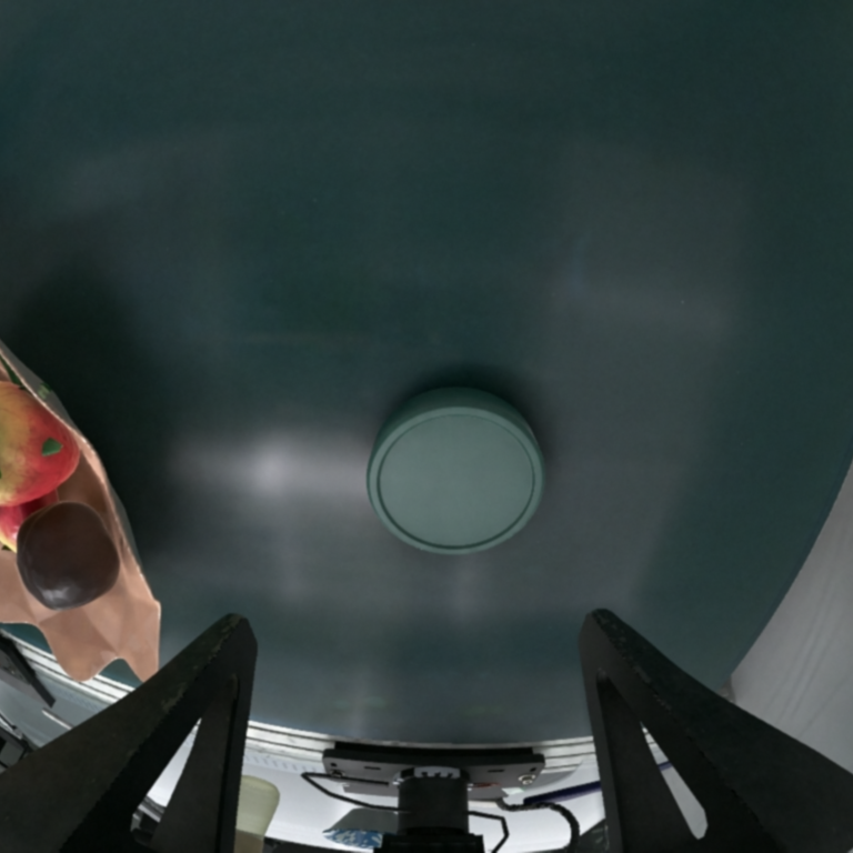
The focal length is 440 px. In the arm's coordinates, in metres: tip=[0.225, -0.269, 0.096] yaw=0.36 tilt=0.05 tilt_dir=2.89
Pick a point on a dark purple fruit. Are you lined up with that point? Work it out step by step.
Dark purple fruit: pixel (63, 549)
Going straight down, the gripper lands at: (424, 452)
Gap right in the picture ≈ -0.179 m
Gap up in the picture ≈ -0.038 m
Picture right, in the arm's axes = (cos(yaw), sin(yaw)) = (cos(0.36), sin(0.36)) = (0.936, 0.352)
Picture up, in the arm's axes = (-sin(yaw), cos(yaw)) = (-0.352, 0.936)
Move = gap right × picture right + gap up × picture up = -0.179 × (0.936, 0.352) + (-0.038) × (-0.352, 0.936) = (-0.154, -0.099) m
Goal = tip + move = (0.225, -0.269) + (-0.154, -0.099) = (0.071, -0.368) m
Distance to move = √((-0.154)² + (-0.099)²) = 0.183 m
Lined up (within 0.02 m)? 0.183 ≥ 0.02, so no
